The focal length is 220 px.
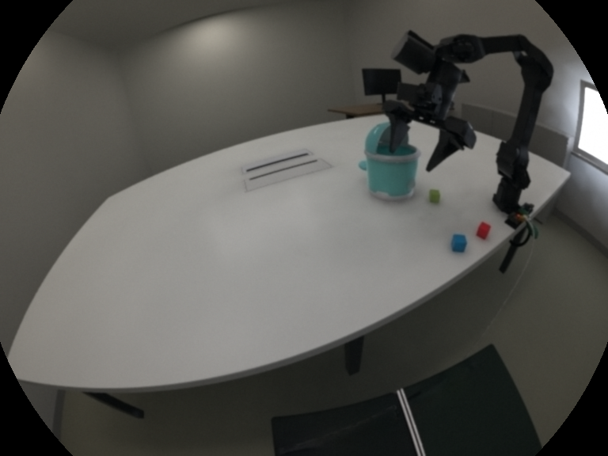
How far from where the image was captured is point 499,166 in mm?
378

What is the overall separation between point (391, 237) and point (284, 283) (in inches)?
9.11

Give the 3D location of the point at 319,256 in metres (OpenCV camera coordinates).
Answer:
(0.030, 0.054, 0.425)

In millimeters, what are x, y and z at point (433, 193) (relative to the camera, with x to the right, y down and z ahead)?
(323, -86, 491)

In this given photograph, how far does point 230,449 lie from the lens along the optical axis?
57.7cm

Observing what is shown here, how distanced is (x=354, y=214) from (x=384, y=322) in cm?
27.6

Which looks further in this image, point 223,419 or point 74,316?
point 223,419

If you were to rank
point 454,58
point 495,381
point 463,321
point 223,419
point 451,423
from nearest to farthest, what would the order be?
point 454,58, point 451,423, point 495,381, point 223,419, point 463,321

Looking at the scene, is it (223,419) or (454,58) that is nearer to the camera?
(454,58)

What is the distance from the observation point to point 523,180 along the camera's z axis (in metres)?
0.326

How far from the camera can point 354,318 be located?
30.4 centimetres

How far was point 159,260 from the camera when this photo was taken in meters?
0.499

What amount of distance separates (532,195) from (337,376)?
1.041 metres

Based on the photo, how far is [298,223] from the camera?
1.728 feet

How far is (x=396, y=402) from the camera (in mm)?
396

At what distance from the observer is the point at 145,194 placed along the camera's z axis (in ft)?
3.339

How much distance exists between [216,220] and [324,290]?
401 mm
